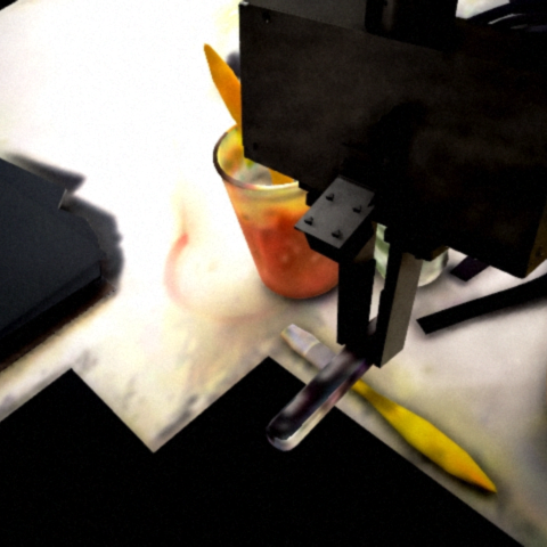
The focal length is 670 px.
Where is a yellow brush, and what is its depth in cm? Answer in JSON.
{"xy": [455, 466], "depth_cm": 46.5}
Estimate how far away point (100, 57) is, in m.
1.048
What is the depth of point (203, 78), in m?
0.943
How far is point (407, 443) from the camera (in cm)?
49.5
